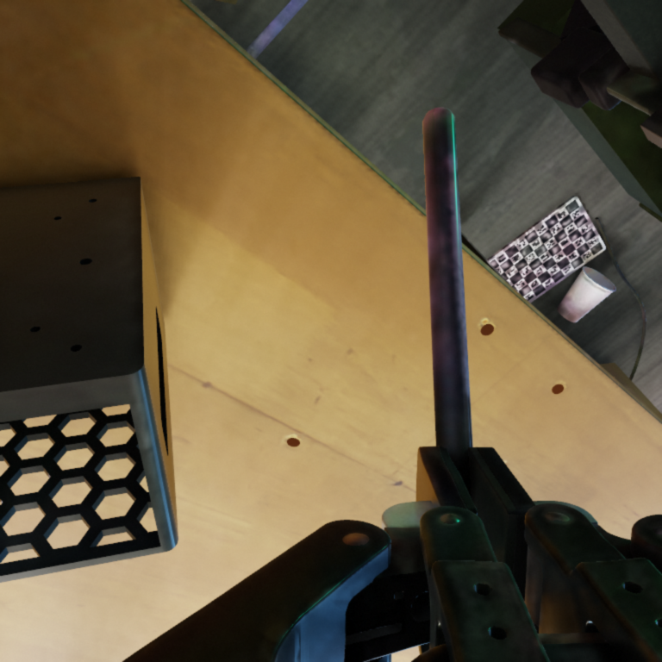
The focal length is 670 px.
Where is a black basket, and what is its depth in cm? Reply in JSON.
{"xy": [99, 252], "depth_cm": 23.4}
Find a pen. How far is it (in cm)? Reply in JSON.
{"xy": [455, 366], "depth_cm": 17.2}
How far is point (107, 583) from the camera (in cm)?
43.8
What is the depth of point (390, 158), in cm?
125.8
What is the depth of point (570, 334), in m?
1.641
